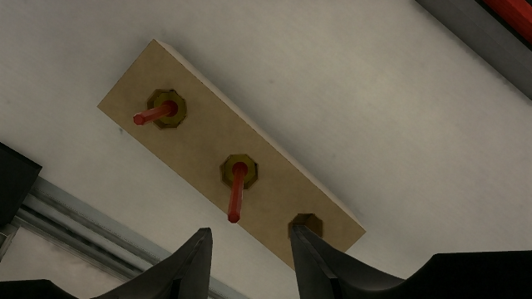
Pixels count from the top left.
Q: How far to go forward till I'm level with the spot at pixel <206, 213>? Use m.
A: 0.085 meters in the pointing direction.
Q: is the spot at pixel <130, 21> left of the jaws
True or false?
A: true
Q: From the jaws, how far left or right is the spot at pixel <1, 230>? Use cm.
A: Something like 19.5 centimeters to the left.
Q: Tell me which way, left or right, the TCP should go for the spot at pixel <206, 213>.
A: The answer is left.
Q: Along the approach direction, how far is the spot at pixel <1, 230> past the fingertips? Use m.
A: 0.073 meters.
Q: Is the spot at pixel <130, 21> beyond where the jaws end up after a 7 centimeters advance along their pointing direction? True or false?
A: true
